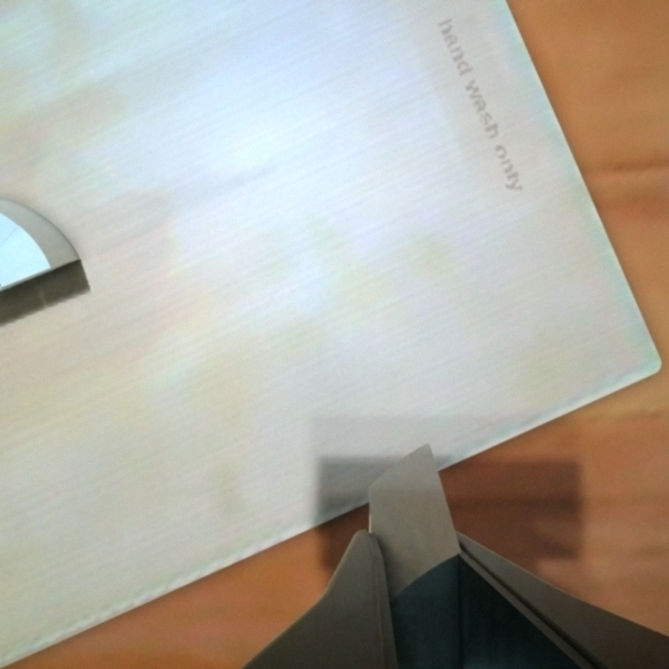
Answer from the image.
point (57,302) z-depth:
0.242 m
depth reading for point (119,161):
0.240 m
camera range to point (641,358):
0.245 m
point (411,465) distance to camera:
0.109 m
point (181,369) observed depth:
0.243 m
